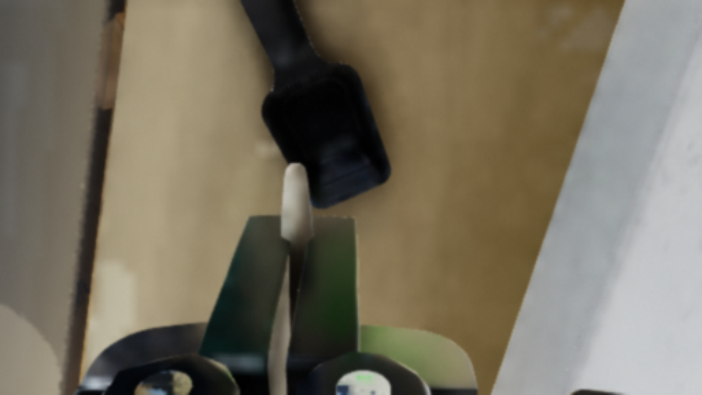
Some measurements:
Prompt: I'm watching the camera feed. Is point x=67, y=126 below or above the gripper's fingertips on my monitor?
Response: Above

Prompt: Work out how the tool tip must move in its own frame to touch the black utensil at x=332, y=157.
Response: Left by 0.1cm, down by 4.6cm, forward by 19.6cm

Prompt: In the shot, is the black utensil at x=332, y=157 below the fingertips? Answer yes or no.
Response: No

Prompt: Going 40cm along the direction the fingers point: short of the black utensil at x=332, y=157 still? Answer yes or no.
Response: No

